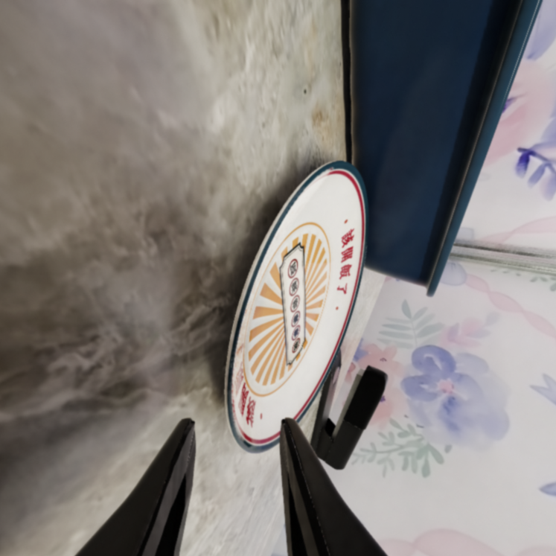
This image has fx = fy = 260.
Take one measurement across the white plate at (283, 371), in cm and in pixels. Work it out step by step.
Actual span ≈ 16.1 cm
Edges: (247, 452), (344, 160)
Span in the image = √((344 − 247)² + (452 − 160)²) = 308 px
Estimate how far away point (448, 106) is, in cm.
12.4
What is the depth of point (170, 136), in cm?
7.6
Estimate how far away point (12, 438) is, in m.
0.064
